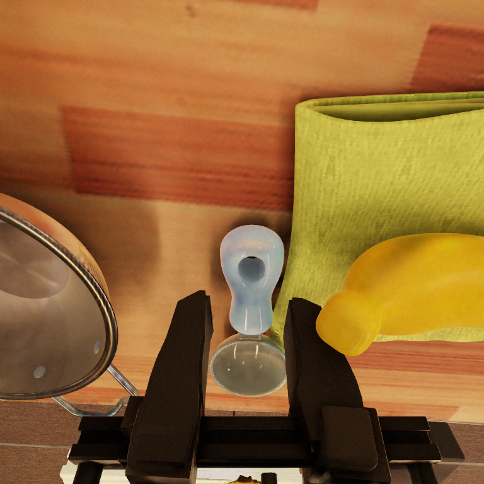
Prompt: Tell me if the tool tip is pointed at pixel 69,113 with no more than 0.04 meters of miss. (Y/N)
Response: N

Prompt: Work out how far the gripper fingertips are from pixel 363,92. In meters, please.
Response: 0.084 meters

Prompt: Going 0.063 meters along the direction the fingers point: short of pixel 69,113 still? (Y/N)
Response: N

